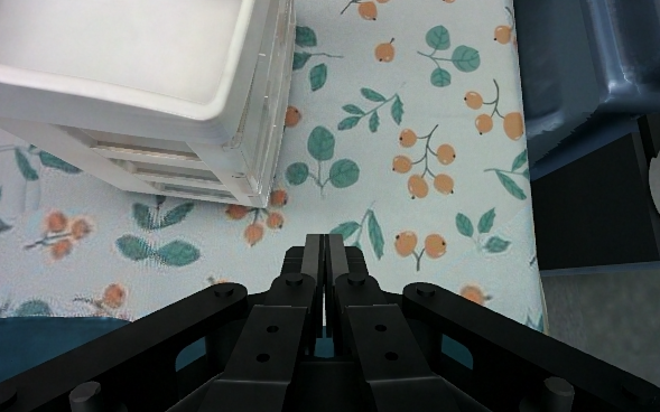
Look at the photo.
Measured from the camera, the spot at <585, 247> is 20.6 inches away.
Measured from the camera, the spot at <223, 129> is 8.1 inches away.
Measured from the camera, the spot at <365, 218> is 16.0 inches away.
Measured from the camera, the spot at <416, 186> is 16.3 inches away.
Measured from the camera, the spot at <424, 367> is 2.8 inches away.
Measured from the camera, the spot at <16, 53> is 8.7 inches away.
The spot at <459, 17> sits 18.0 inches from the camera.
Straight-line distance, the spot at <585, 247> to the spot at <365, 218>: 12.7 inches.
